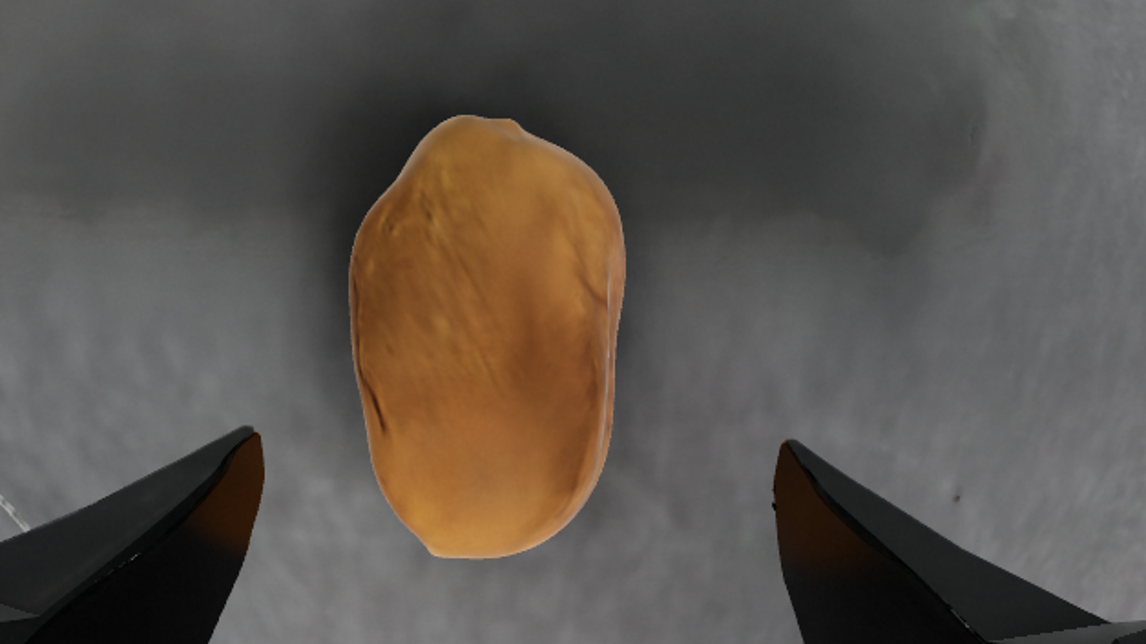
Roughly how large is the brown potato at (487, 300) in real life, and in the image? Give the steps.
Actual size: about 8.6 cm
Opposite edges: (487, 118), (487, 558)
Apparent size = 558 - 118 = 440 px
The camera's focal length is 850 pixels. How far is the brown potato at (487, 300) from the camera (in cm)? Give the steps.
Depth = focal length * actual size / apparent size = 850 * 8.6 / 440 = 16.6 cm
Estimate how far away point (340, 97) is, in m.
0.212
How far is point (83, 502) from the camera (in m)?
0.188
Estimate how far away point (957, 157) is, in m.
0.215
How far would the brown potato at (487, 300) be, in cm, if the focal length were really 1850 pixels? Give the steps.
Depth = focal length * actual size / apparent size = 1850 * 8.6 / 440 = 36.2 cm
